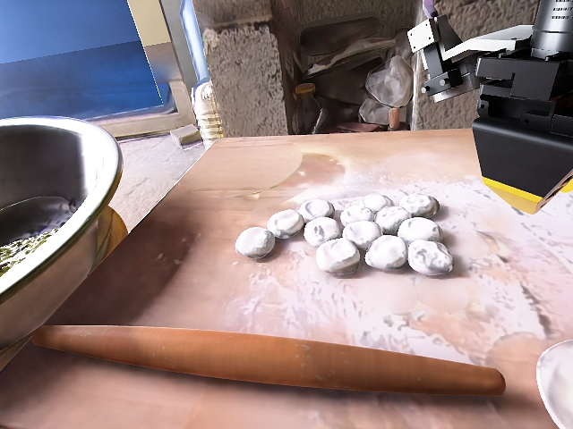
Prompt: What's the distance to the spot at pixel x=123, y=346 from the camera position? Roughly is fine.
Response: The range from the camera to the spot at pixel x=123, y=346 is 20 cm.

Prompt: Say the depth of the white dough ball at pixel x=440, y=260. Roughly is fine.
Response: The camera is separated from the white dough ball at pixel x=440, y=260 by 24 cm.

Prompt: How far apart, point to point, are the spot at pixel x=55, y=242 and the white dough ball at pixel x=440, y=260? Roughly is fine.
Response: The estimated distance from the white dough ball at pixel x=440, y=260 to the spot at pixel x=55, y=242 is 29 cm.

Prompt: Find the distance between the spot at pixel x=55, y=242 and the camera. Roughly is fine.
Response: The spot at pixel x=55, y=242 has a depth from the camera of 25 cm.

Prompt: More than 14 cm between the camera and the small dough ball at pixel x=329, y=260? Write 1 for yes and 0 for no.
Response: 1

Prompt: The spot at pixel x=84, y=196 or the spot at pixel x=217, y=348, farther from camera?
Response: Comparing the spot at pixel x=84, y=196 with the spot at pixel x=217, y=348, the object at greater depth is the spot at pixel x=84, y=196.

Prompt: How much distance separates the camera from the brown wooden rolling pin at pixel x=128, y=346? Roughly is fine.
Response: The distance between the lens and the brown wooden rolling pin at pixel x=128, y=346 is 20 cm.

Prompt: What distance is the spot at pixel x=526, y=154 from the camera at? Roughly is fine.
Response: In camera coordinates, the spot at pixel x=526, y=154 has a depth of 18 cm.

